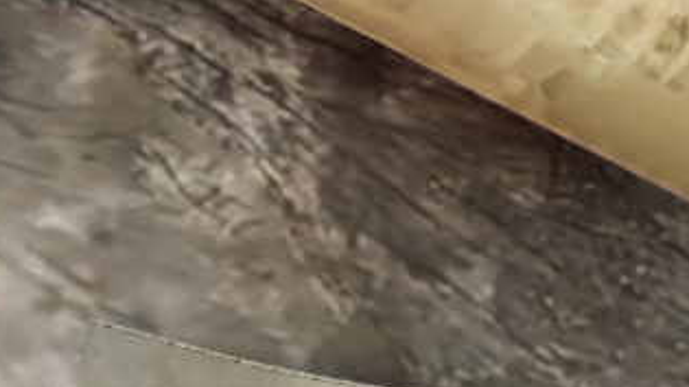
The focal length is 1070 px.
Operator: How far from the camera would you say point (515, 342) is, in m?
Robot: 0.273 m
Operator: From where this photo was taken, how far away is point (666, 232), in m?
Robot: 0.280 m
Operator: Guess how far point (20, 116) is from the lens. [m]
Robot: 0.262 m
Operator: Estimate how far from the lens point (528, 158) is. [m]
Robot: 0.277 m
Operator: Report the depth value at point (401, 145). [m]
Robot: 0.274 m
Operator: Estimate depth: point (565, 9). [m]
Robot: 0.199 m
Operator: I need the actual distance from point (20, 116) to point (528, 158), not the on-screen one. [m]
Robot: 0.129 m
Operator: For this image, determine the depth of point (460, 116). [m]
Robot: 0.276 m
